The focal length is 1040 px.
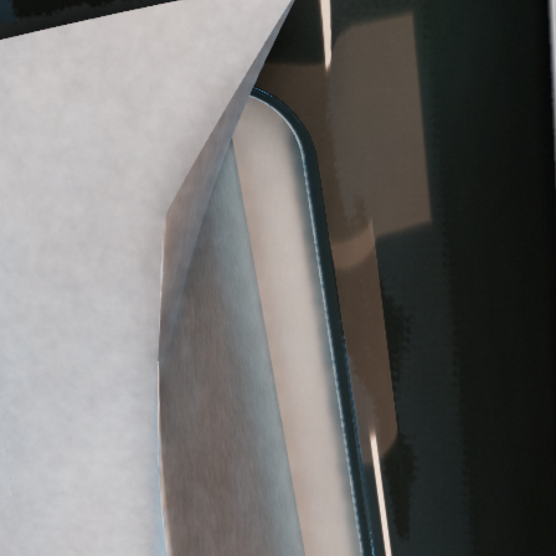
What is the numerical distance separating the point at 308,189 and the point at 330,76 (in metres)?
0.019

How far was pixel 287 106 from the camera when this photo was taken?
15.8 centimetres

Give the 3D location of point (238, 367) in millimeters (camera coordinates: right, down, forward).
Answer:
(-6, 15, 170)

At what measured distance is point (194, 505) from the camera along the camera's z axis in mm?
134

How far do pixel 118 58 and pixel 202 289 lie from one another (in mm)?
33

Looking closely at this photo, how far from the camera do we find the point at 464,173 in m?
0.166

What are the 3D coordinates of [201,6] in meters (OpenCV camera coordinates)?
(-0.010, -0.034, 0.133)

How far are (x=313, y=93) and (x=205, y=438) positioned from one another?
0.178 ft

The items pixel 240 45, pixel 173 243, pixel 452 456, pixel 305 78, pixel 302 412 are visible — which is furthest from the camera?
pixel 302 412

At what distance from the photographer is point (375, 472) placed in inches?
7.19

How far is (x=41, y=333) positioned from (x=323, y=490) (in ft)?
0.324

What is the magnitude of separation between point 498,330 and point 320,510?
7.1cm

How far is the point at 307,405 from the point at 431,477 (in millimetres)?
40

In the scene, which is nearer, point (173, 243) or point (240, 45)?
point (173, 243)

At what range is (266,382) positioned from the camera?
0.199 metres

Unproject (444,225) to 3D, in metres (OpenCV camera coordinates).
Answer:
(0.027, -0.009, 0.168)

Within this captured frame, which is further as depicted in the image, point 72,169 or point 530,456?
point 530,456

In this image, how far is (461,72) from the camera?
16.0 cm

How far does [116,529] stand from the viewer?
15.7cm

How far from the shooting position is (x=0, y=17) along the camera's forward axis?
156mm

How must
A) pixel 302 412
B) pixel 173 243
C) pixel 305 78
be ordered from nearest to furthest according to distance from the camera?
pixel 173 243 → pixel 305 78 → pixel 302 412

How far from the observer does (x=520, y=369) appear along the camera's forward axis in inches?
7.17

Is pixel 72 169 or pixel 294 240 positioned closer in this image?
pixel 72 169
